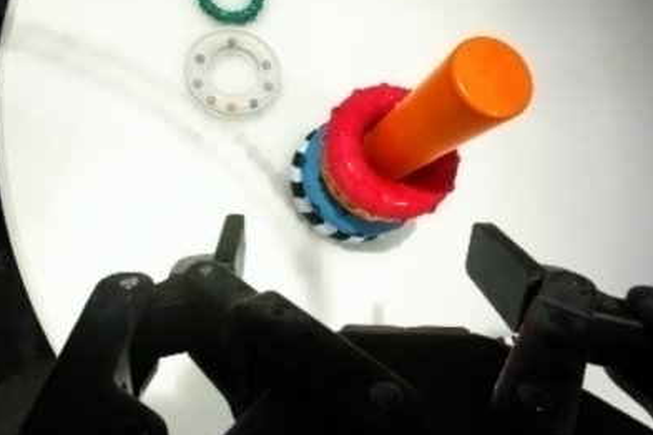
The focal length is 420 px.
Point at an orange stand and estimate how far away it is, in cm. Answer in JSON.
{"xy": [424, 122], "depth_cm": 20.4}
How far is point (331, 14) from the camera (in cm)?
40.8
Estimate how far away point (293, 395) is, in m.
0.08
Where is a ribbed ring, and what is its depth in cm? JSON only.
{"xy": [426, 198], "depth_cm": 26.0}
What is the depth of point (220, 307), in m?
0.10
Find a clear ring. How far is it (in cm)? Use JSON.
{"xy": [200, 62], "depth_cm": 34.0}
